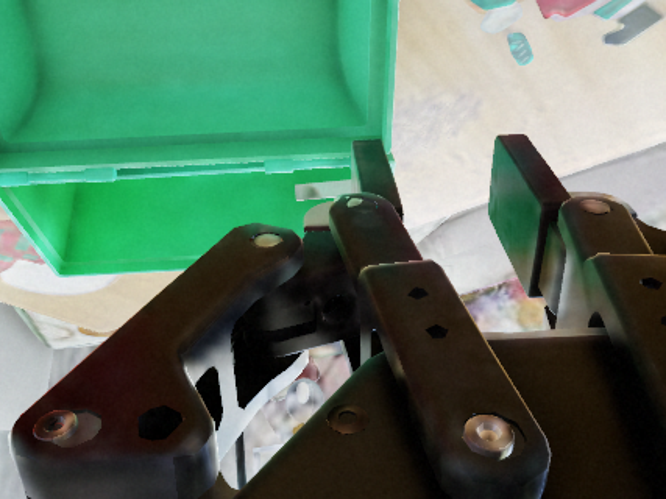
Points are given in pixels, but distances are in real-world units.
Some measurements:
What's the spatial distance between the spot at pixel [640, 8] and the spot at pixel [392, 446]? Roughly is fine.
24 cm.
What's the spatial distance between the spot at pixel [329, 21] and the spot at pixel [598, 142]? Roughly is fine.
17 cm.
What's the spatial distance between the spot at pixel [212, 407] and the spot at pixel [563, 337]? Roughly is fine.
5 cm.
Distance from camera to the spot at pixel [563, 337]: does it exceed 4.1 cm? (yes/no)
Yes.
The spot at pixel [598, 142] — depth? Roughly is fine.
35 cm.
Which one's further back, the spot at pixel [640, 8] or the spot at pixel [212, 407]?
The spot at pixel [640, 8].
